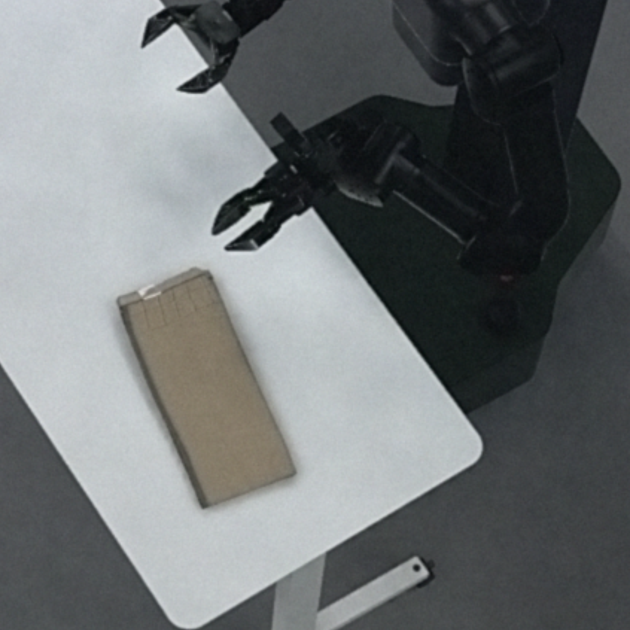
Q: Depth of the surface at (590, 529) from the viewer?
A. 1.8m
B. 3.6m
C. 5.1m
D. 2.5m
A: C. 5.1m
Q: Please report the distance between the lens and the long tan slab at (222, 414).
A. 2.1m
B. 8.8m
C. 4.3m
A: C. 4.3m
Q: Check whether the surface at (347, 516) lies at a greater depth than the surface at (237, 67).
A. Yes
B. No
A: B. No
